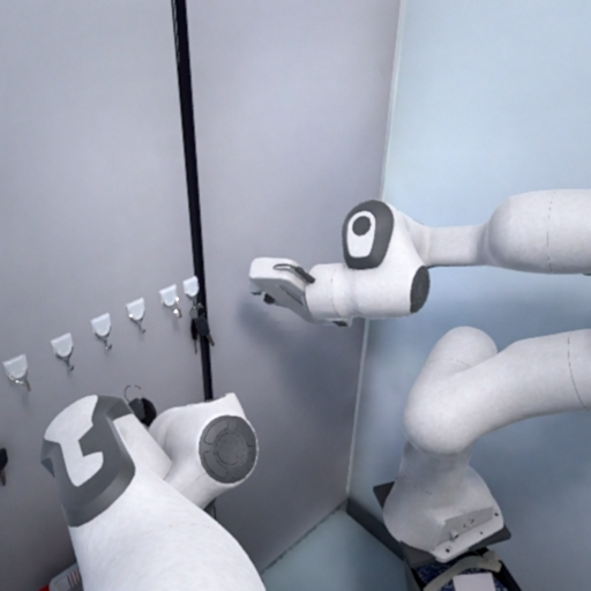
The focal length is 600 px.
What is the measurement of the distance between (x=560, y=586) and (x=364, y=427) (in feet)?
1.880

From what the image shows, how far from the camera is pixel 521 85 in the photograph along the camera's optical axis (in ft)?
3.157

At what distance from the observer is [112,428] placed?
1.760 ft

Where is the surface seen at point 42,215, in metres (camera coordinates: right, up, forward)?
(-0.315, 0.100, 0.748)

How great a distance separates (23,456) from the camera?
88.7 cm

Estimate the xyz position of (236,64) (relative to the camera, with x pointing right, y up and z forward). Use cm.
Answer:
(-8.5, 32.9, 85.6)

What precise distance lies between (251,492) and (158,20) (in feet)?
3.378

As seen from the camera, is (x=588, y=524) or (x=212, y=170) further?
(x=588, y=524)

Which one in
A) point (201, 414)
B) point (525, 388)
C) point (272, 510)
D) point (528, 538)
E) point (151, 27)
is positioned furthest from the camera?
point (272, 510)

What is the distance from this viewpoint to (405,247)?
2.876 feet

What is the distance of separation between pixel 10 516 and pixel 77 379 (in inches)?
9.47

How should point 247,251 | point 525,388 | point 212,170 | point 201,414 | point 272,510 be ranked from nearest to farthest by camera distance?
1. point 201,414
2. point 525,388
3. point 212,170
4. point 247,251
5. point 272,510

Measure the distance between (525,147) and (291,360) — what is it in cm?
61.6

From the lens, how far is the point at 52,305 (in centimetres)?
81.3

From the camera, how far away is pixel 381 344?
56.83 inches

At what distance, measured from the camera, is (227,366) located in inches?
44.73

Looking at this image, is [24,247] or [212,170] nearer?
[24,247]

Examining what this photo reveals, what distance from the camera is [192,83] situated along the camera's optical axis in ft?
2.689

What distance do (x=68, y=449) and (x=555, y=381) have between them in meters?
0.607

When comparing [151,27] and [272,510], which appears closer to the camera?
[151,27]

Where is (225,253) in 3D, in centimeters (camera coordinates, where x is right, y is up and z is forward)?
(-11.6, 7.0, 100.4)

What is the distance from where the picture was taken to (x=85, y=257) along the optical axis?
2.686 feet

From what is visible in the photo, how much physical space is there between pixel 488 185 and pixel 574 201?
34.5 cm
